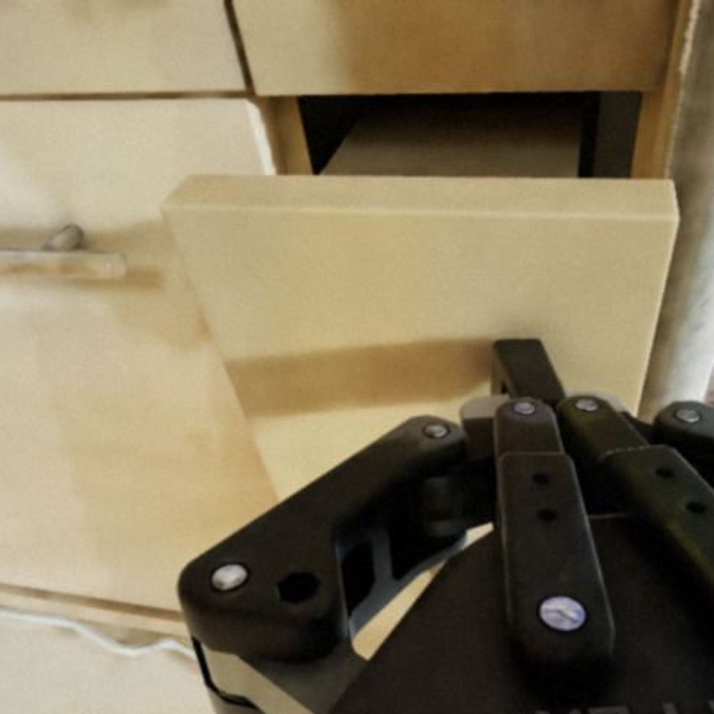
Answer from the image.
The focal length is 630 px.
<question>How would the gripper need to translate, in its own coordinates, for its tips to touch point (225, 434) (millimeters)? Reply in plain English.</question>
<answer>Estimate: 128 millimetres left, 105 millimetres down and 149 millimetres forward.</answer>
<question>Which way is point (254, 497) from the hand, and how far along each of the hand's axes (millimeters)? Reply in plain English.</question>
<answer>Point (254, 497) is 122 millimetres left, 159 millimetres down and 163 millimetres forward.</answer>
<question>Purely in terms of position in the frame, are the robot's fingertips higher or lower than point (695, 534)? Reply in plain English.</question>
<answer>The robot's fingertips are higher in the frame.</answer>
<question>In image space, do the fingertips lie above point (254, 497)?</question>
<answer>Yes.</answer>
